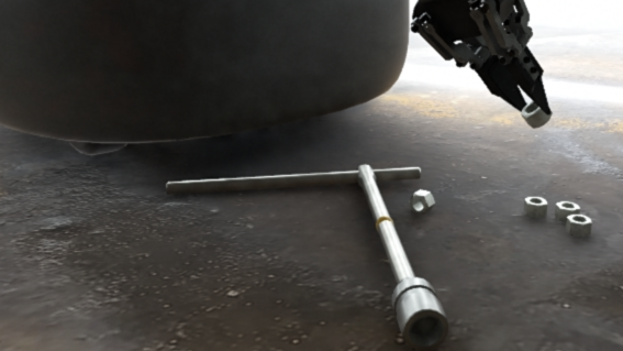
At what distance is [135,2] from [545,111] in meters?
0.382

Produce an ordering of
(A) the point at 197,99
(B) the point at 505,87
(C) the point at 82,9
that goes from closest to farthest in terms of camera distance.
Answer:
(B) the point at 505,87 < (C) the point at 82,9 < (A) the point at 197,99

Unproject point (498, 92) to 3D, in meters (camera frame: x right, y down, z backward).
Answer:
(0.147, -0.064, -0.532)

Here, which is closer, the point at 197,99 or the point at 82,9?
the point at 82,9

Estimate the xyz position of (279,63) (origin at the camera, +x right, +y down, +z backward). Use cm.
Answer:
(-3.2, -11.7, -72.8)

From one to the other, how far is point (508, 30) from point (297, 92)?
0.308 meters

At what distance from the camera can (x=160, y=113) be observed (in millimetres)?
696

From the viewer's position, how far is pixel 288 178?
72.1cm

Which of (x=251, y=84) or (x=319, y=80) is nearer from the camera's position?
(x=251, y=84)

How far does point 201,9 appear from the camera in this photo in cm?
67.1

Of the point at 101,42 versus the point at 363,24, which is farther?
the point at 363,24

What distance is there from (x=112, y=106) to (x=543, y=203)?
0.419m

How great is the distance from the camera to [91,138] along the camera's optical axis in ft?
2.341

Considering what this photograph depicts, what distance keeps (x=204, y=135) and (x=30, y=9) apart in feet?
0.645

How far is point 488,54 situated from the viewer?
524mm

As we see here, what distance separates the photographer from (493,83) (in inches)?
20.71

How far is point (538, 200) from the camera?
2.133 feet

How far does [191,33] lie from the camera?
2.211ft

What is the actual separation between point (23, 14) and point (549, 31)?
6.345ft

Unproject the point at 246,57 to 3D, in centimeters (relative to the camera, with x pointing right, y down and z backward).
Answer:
(-6.4, -11.8, -70.5)

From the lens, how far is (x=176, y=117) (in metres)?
0.702

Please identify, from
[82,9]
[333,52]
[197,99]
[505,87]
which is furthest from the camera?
[333,52]

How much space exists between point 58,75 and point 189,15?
13.2 centimetres
